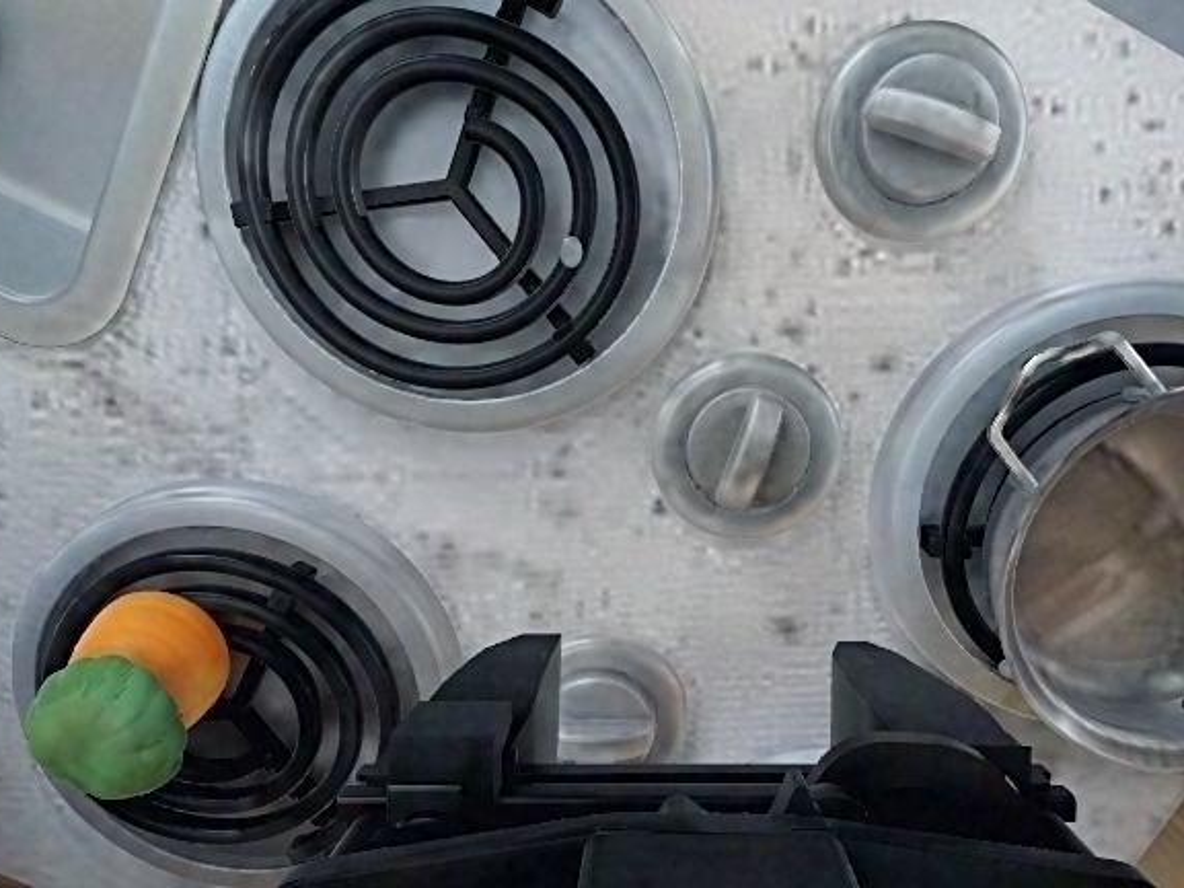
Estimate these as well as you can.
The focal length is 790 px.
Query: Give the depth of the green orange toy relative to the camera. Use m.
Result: 0.18 m
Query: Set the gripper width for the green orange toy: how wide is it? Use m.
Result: 0.03 m
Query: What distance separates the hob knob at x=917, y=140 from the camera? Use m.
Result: 0.20 m
